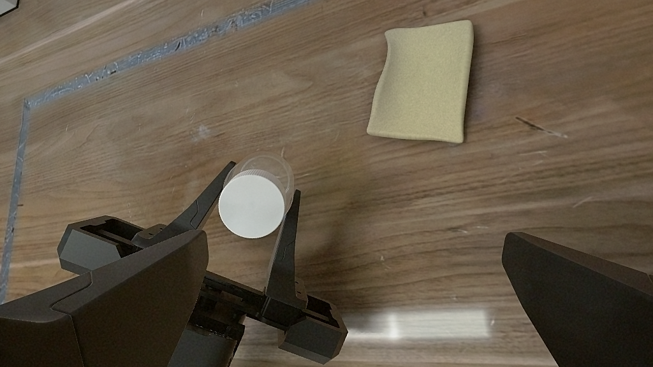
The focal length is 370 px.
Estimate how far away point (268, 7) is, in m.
0.42
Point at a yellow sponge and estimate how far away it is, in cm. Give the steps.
Pixel: (412, 101)
Edges: (414, 139), (426, 26)
Size in the image = sqrt((426 - 414)^2 + (139 - 26)^2) = 114 px
True size ≈ 10.1 cm
Depth = focal length * true size / size in the image = 370 * 10.1 / 114 = 32.8 cm
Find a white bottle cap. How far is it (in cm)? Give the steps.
Pixel: (242, 206)
Edges: (252, 169), (252, 238)
Size in the image = 238 - 169 = 69 px
True size ≈ 3.9 cm
Depth = focal length * true size / size in the image = 370 * 3.9 / 69 = 20.9 cm
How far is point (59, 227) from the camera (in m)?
0.48
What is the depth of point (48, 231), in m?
0.49
